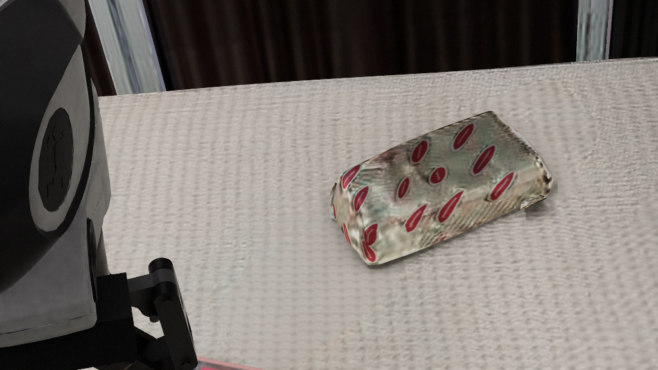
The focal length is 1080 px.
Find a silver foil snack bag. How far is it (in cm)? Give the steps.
Location: (479, 168)
Opposite edges: (339, 225), (533, 147)
Apparent size = √((533 - 339)² + (225 - 147)²) = 209 px
True size ≈ 15.8 cm
Depth = focal length × true size / apparent size = 1080 × 15.8 / 209 = 81.6 cm
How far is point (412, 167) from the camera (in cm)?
80.4
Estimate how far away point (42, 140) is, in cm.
32.2
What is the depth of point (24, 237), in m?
0.320
